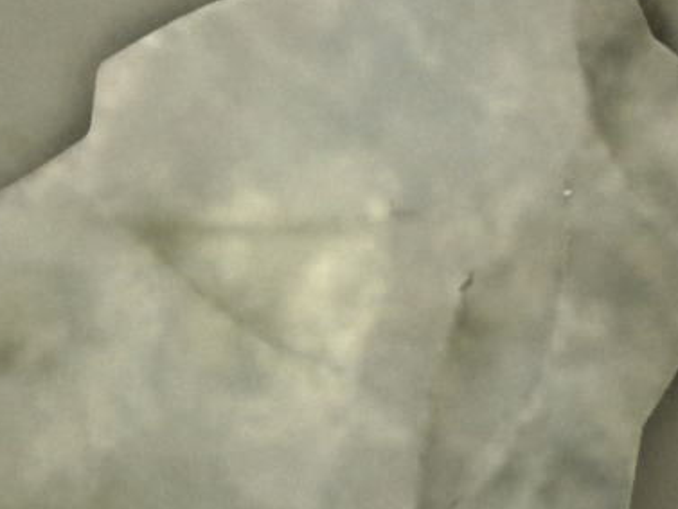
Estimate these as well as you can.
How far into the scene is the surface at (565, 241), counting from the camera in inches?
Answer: 7.6 in
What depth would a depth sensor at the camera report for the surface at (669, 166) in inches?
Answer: 8.0 in
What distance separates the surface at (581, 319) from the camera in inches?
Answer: 7.7 in
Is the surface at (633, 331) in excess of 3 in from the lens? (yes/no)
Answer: yes
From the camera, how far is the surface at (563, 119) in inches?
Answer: 7.7 in
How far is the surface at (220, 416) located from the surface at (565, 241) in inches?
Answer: 1.9 in
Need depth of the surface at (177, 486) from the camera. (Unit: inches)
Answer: 7.9 in
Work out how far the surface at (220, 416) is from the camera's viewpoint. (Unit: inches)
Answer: 7.7 in
